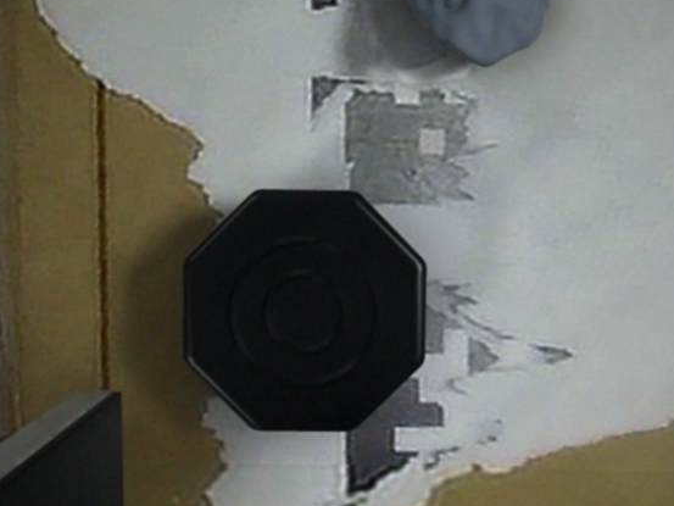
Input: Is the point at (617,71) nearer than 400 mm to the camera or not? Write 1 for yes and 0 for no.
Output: 1
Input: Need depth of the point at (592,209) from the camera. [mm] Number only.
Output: 177
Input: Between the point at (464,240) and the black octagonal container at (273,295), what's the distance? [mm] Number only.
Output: 53
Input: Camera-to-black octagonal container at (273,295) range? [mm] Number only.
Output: 151
